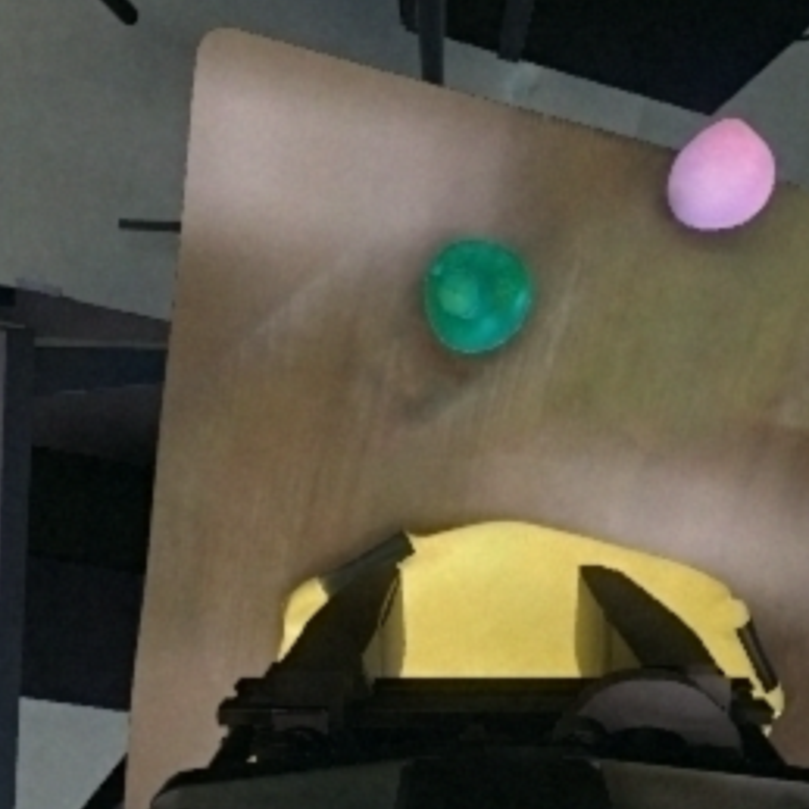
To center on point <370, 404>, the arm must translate left.
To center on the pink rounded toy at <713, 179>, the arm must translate right.
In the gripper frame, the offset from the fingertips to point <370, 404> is 58 mm left, 44 mm up and 129 mm forward.
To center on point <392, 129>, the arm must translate left.
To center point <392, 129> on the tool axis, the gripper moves 43 mm left and 167 mm up.
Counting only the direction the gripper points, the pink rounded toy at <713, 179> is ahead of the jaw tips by 100 mm.
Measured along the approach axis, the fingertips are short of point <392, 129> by 129 mm.
